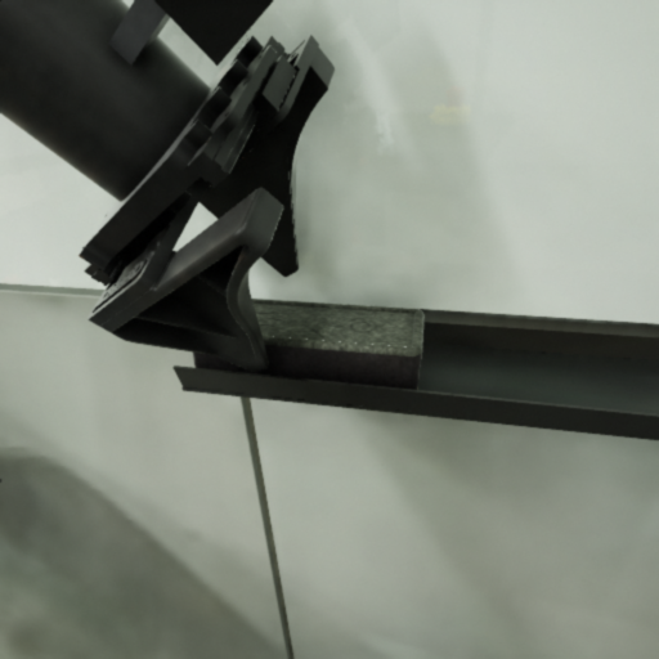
need distance the marker tray located at (497,389) to point (404,179)
Spell it out.
One hundred twenty-six millimetres.

Point (467,551) and point (119,107): distance? Spell it out.
Four hundred thirteen millimetres.

Looking at this photo, what's the depth of point (457,66)? Spell it out.
Two hundred twenty millimetres.

